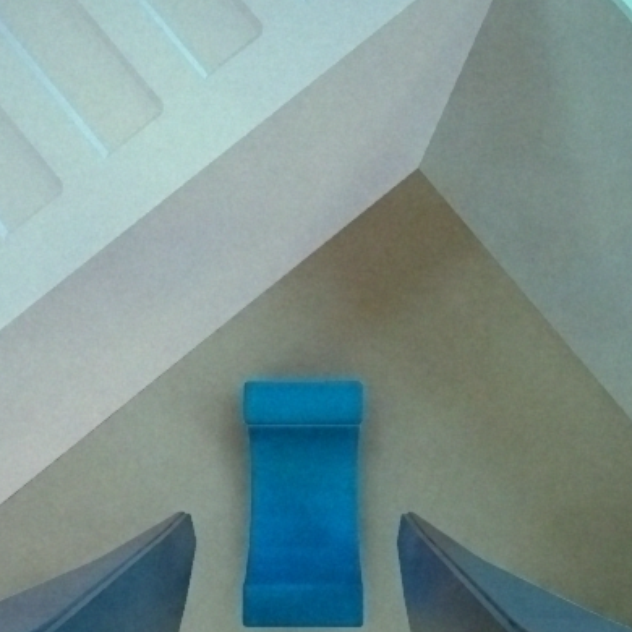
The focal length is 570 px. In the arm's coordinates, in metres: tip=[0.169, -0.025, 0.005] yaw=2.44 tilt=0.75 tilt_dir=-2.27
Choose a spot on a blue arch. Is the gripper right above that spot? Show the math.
Blue arch: at (292, 477)
Spot straight below the gripper: (299, 503)
Error right in the image ~ -0.002 m
Error up in the image ~ 0.007 m
Image right, in the arm's axes = (cos(yaw), sin(yaw)) = (cos(2.44), sin(2.44)) = (-0.764, 0.645)
Image up, in the arm's axes = (-sin(yaw), cos(yaw)) = (-0.645, -0.764)
Move = error right * image right + error up * image up = -0.002 * (-0.764, 0.645) + 0.007 * (-0.645, -0.764) = (-0.003, -0.007) m
Target = tip + move = (0.169, -0.025) + (-0.003, -0.007) = (0.166, -0.032) m
Distance to move = sqrt((-0.003)**2 + (-0.007)**2) = 0.008 m
Lined up (within 0.02 m)? 0.008 < 0.02, so yes
